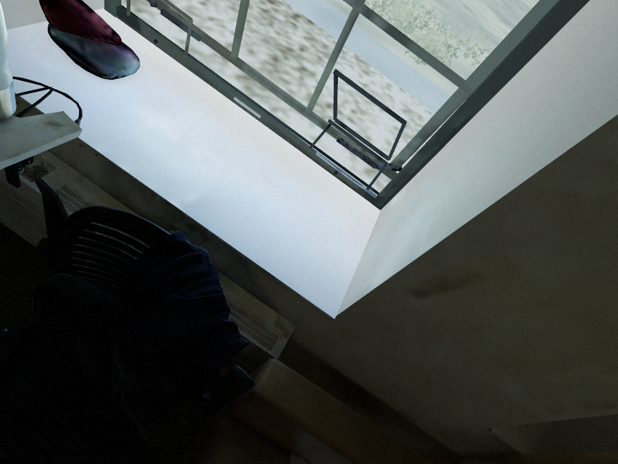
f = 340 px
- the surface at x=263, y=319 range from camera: 0.998 meters.
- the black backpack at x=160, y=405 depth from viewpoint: 0.653 meters.
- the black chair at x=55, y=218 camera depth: 0.715 meters.
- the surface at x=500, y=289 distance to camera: 0.619 meters.
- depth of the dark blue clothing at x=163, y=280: 0.682 meters.
